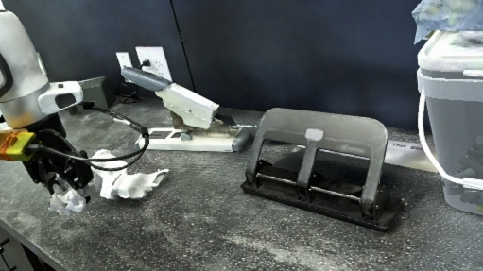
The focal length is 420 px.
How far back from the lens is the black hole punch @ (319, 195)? 0.691 m
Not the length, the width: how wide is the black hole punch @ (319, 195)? 0.230 m
